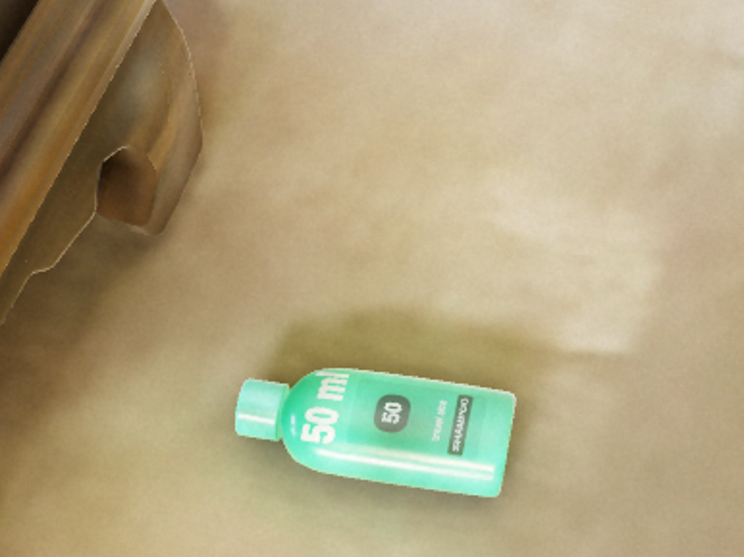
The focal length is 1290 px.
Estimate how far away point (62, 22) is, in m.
0.41
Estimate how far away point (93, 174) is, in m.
0.44
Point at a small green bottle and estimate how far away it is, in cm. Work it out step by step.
Position in the image: (361, 415)
Opposite edges: (237, 404), (508, 446)
Apparent size = √((508 − 237)² + (446 − 404)²) = 274 px
Physical size ≈ 9.7 cm
Depth = focal length × physical size ÷ apparent size = 1290 × 9.7 ÷ 274 = 45.7 cm
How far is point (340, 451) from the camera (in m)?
0.45
